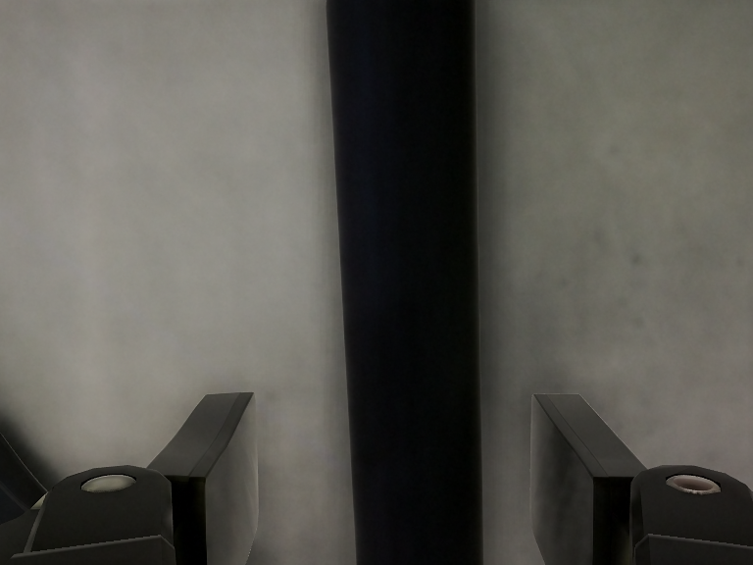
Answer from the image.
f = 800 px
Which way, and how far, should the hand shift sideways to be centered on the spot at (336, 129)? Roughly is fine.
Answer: Left: 1 cm
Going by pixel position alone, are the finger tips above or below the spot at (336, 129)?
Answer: Below
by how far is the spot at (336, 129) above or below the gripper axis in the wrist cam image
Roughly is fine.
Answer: Up: 5 cm
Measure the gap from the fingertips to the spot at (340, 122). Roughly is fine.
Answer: 5 cm
